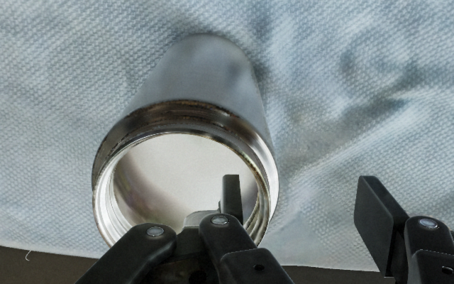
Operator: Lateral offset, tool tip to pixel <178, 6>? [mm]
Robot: 68 mm left.
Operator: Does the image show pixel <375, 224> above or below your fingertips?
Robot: Below.
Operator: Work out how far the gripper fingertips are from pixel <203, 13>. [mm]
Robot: Around 208 mm.
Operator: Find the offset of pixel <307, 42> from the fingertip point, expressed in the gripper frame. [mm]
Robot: 39 mm right, then 42 mm up, then 205 mm forward.
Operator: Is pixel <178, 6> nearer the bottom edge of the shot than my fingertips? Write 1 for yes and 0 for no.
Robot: 0.
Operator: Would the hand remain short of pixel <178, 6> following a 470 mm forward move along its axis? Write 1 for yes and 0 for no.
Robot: 0
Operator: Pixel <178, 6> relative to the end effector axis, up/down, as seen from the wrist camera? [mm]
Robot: 72 mm up.
